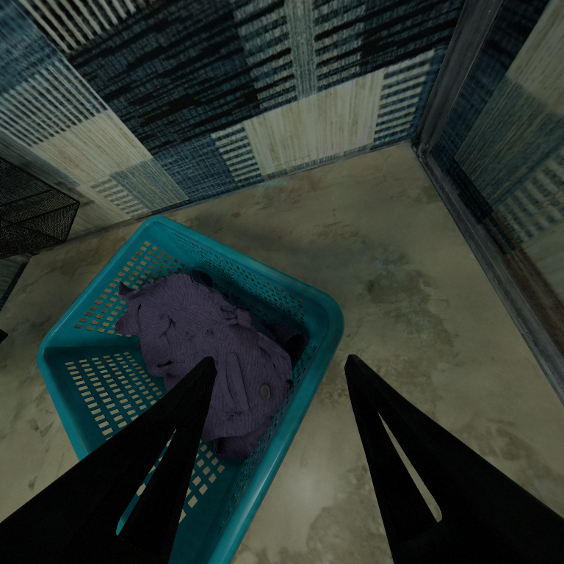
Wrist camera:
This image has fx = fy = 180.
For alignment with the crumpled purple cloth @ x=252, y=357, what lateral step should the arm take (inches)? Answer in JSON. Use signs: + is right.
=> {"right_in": -1.4}
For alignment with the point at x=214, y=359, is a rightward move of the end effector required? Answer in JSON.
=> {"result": false}
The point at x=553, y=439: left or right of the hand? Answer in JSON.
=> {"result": "right"}
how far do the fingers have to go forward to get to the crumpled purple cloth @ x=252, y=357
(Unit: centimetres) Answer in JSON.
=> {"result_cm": 8.7}
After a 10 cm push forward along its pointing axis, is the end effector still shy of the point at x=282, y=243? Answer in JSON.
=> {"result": true}
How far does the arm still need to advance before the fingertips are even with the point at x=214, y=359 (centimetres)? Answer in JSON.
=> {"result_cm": 10.3}
